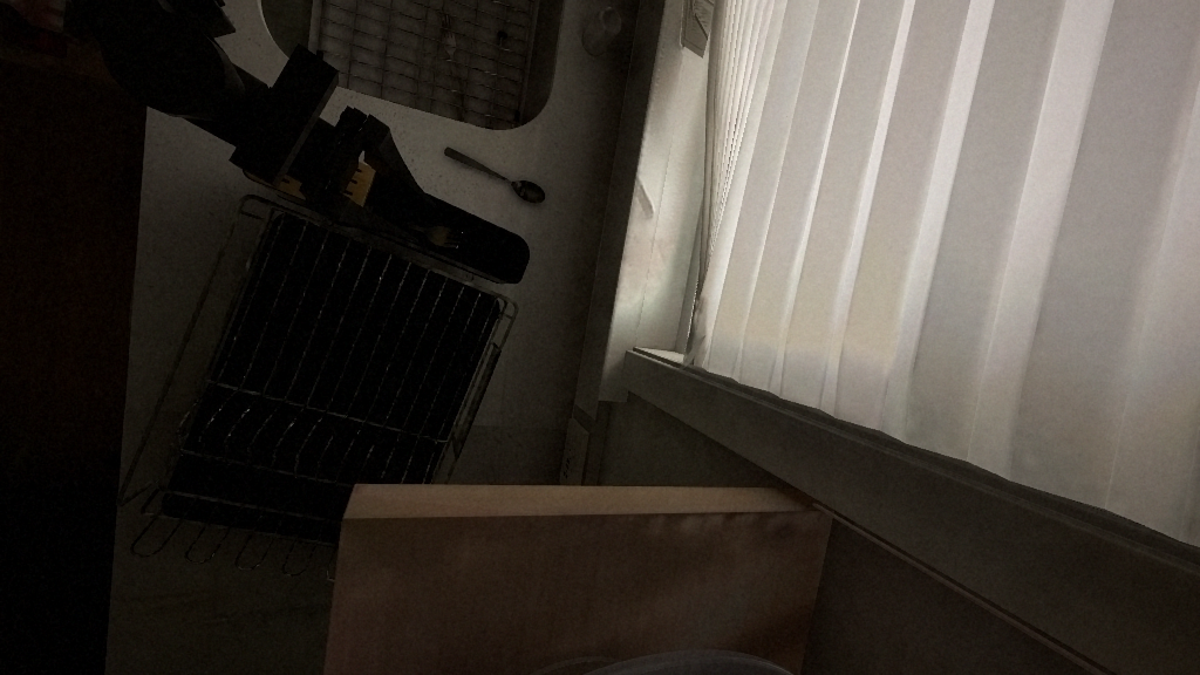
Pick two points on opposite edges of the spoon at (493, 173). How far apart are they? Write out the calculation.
True size ≈ 16.6 cm
Opposite edges: (445, 149), (544, 199)
Size in pixels = √((544 - 445)² + (199 - 149)²) = 111 px
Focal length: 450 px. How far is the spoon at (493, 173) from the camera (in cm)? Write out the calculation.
Distance from the camera = focal length · true size / size in pixels = 450 · 16.6 / 111 = 67.3 cm
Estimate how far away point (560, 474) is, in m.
0.81
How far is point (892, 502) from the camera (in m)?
0.27
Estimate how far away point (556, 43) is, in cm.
74.9
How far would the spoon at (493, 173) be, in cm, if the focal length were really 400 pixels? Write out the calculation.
Distance from the camera = focal length · true size / size in pixels = 400 · 16.6 / 111 = 59.8 cm
